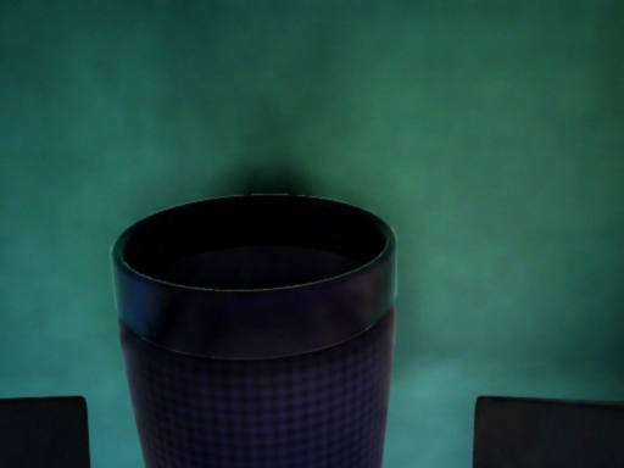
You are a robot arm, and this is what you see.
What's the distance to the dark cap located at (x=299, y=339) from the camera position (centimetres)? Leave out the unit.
7.7
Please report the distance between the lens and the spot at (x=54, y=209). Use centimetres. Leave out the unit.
11.0
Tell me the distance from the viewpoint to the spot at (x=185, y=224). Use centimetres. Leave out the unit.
10.4
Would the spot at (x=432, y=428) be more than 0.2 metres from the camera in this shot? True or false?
False.
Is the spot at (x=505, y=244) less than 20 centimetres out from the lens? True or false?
True.
